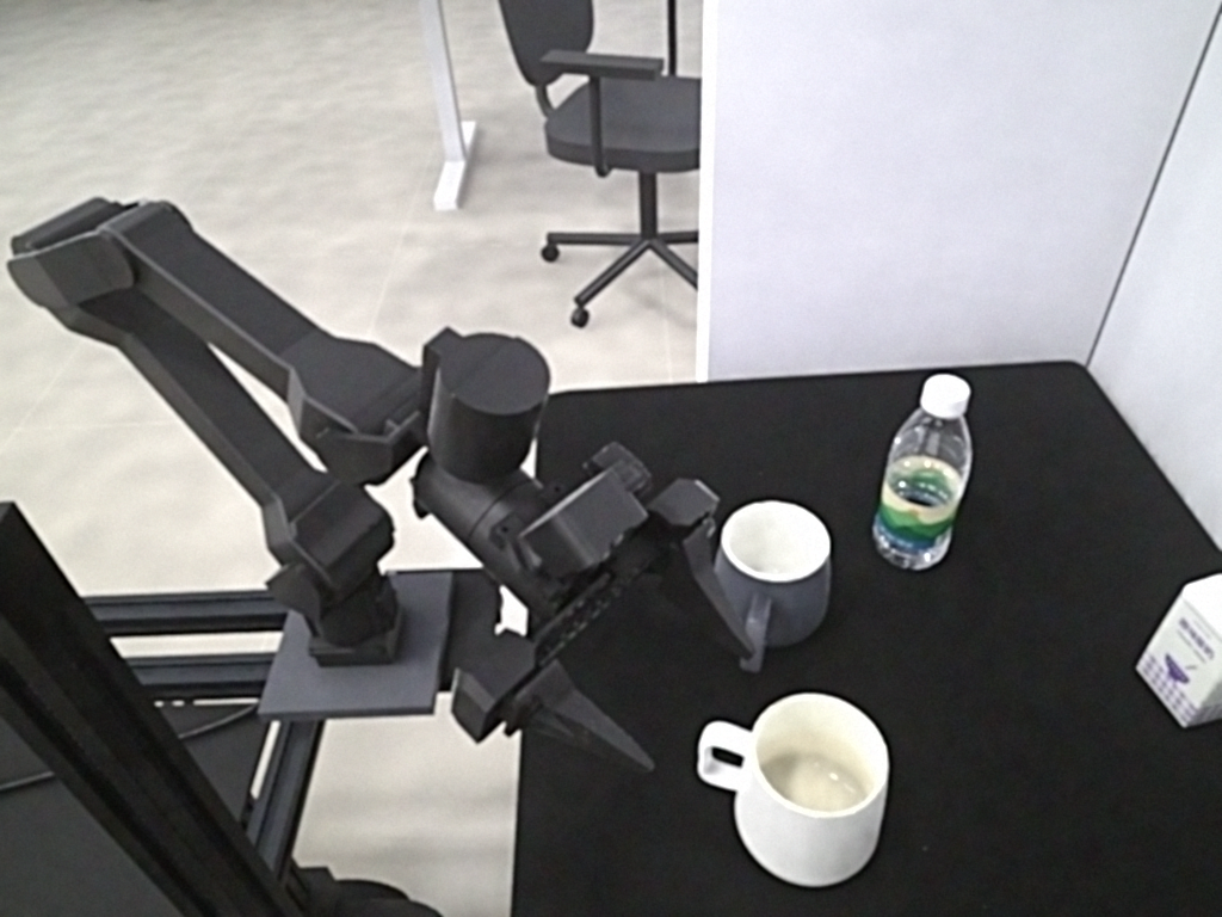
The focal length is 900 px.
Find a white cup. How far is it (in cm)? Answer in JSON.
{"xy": [803, 765], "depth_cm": 64.0}
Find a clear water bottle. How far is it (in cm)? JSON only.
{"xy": [933, 473], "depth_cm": 69.8}
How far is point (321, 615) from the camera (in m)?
0.674
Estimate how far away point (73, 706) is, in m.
0.317
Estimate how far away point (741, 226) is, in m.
0.883
